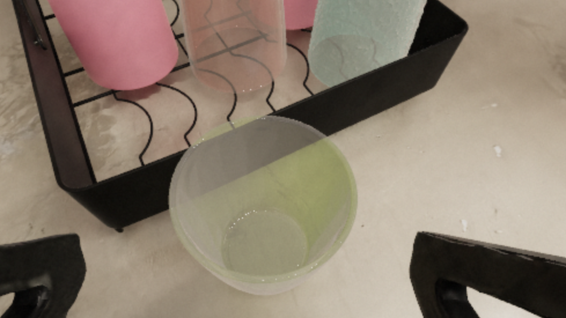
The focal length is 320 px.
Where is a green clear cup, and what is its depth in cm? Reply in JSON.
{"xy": [240, 191], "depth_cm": 20.5}
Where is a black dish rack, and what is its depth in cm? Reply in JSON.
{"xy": [130, 186], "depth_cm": 16.9}
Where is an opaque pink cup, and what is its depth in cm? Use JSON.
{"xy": [122, 16], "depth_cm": 21.0}
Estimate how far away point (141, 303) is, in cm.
20.4
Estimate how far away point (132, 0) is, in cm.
20.8
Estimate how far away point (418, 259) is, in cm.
8.2
